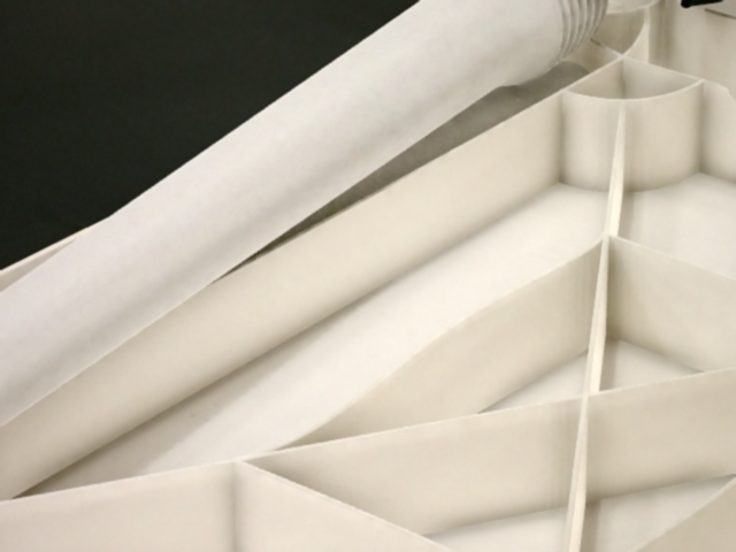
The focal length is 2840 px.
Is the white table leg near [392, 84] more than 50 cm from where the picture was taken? Yep
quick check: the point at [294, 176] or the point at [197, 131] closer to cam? The point at [294, 176]
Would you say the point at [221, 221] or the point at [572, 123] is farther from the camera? The point at [572, 123]
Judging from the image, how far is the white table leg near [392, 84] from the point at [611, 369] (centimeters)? 12.1 cm
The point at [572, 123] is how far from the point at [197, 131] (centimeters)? 15.3 cm
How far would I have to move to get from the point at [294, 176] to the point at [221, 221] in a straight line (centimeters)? 4.0 cm
